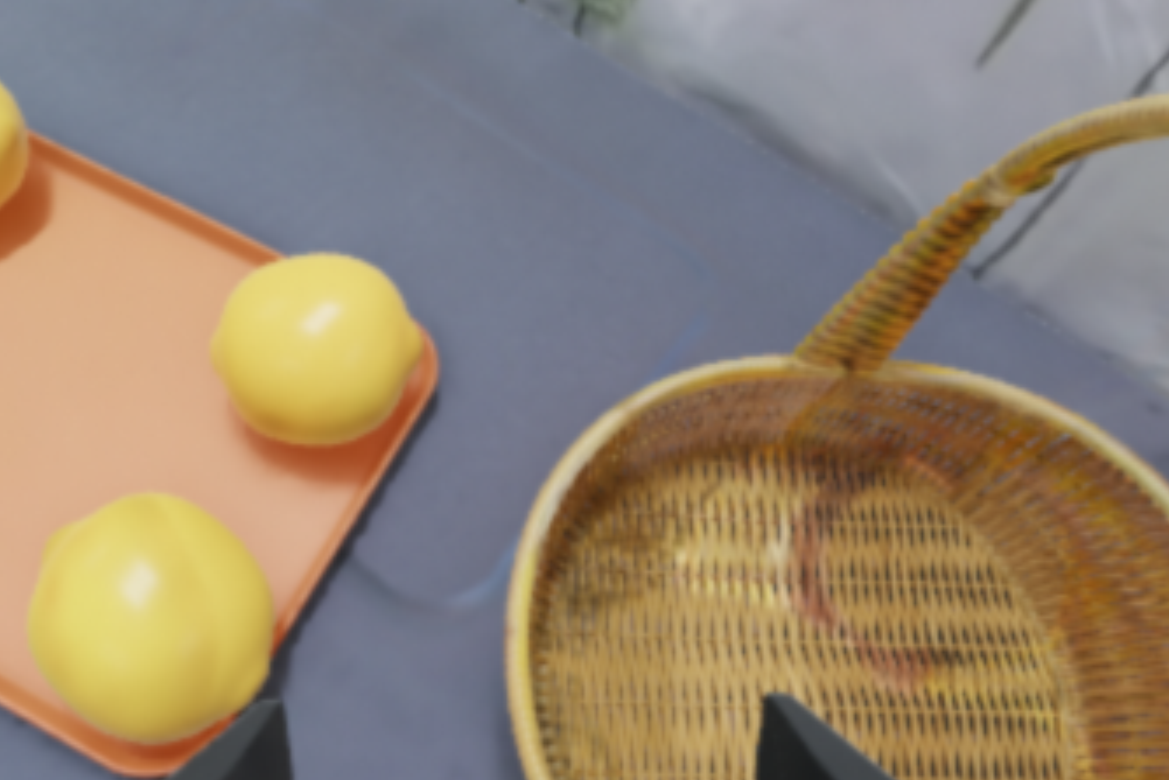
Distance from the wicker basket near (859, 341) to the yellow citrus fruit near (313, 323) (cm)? 19.9 centimetres
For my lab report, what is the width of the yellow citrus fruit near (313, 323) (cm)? 7.5 centimetres
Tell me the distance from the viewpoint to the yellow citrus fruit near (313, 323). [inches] 13.0 inches
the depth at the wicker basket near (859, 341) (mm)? 320 millimetres
